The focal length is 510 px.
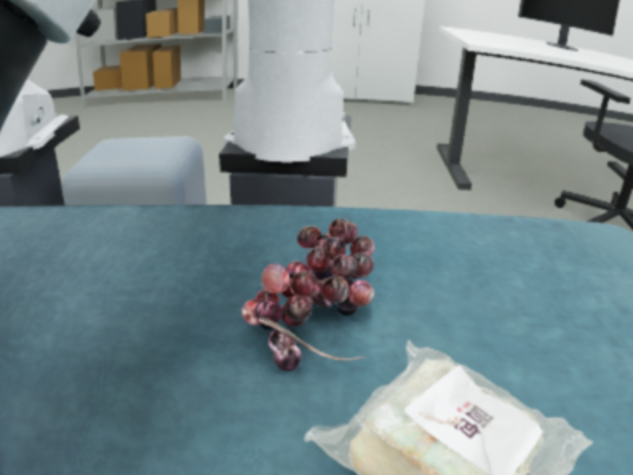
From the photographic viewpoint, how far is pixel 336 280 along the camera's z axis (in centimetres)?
36.5

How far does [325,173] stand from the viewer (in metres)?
0.671

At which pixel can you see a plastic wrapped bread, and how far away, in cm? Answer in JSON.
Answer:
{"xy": [481, 434], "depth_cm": 24.2}

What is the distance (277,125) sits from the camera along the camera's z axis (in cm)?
64.4

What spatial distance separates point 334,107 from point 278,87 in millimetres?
84

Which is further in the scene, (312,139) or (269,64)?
(312,139)

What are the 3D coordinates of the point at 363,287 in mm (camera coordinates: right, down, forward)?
(36, 38, 391)

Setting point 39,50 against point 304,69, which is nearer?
point 39,50

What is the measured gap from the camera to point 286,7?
0.573 metres

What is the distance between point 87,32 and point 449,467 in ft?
0.824

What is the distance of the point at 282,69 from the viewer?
0.612 metres

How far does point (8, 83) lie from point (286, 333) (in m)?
0.260

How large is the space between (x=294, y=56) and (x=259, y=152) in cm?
13.3

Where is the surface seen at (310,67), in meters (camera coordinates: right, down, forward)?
(-0.010, -0.212, 0.619)

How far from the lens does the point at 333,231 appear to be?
0.423 meters

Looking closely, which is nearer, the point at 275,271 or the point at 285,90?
the point at 275,271

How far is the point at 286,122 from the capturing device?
64.1cm

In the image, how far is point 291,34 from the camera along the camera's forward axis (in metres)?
0.590
